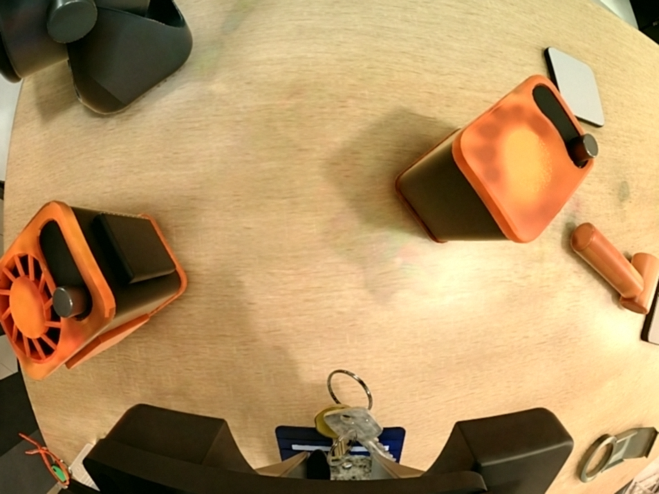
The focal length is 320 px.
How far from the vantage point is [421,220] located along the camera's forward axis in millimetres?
195

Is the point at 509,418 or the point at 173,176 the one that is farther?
the point at 173,176

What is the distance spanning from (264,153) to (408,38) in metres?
0.14

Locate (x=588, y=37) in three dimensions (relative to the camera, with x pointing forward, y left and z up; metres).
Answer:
(0.219, -0.294, 0.238)

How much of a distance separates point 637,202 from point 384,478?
14.16 inches

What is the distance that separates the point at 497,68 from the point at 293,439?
0.982ft

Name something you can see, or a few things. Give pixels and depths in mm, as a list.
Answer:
- mini fan (105, 261): 113 mm

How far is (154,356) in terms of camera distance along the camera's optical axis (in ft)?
0.62

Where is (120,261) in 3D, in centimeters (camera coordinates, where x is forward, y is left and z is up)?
(11.9, 9.2, -0.6)

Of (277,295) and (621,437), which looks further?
(621,437)

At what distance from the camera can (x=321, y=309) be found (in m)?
0.20

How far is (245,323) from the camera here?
0.634 feet

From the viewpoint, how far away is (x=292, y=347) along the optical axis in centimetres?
19.6

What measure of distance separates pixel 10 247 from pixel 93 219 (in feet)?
0.15

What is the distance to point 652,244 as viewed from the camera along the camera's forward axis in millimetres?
227

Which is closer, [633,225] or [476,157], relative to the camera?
[476,157]

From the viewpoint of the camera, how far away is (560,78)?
205 mm

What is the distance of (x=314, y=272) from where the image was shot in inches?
7.74
